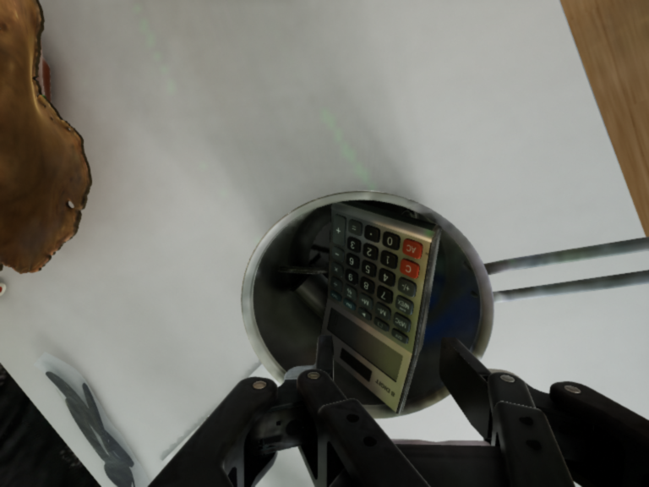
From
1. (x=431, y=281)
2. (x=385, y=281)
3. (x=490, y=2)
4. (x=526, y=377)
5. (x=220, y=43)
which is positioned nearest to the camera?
(x=431, y=281)

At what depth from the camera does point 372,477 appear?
65mm

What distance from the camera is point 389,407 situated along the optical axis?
0.243 m

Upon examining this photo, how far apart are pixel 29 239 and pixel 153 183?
5.43 inches

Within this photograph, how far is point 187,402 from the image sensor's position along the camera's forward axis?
41.0cm

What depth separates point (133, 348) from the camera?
0.399 m

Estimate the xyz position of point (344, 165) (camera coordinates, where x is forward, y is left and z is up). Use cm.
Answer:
(30.0, -1.9, 7.4)

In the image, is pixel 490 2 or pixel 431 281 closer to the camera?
pixel 431 281

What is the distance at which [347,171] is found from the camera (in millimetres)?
301

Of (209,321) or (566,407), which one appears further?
(209,321)

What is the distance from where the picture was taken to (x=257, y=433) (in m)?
0.101

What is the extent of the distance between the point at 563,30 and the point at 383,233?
0.714 feet

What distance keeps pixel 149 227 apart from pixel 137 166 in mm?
64

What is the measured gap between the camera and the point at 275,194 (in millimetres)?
318

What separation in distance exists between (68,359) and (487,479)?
0.523m

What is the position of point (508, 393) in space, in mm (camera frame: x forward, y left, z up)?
(102, -59, -48)

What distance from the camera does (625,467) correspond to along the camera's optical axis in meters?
0.087
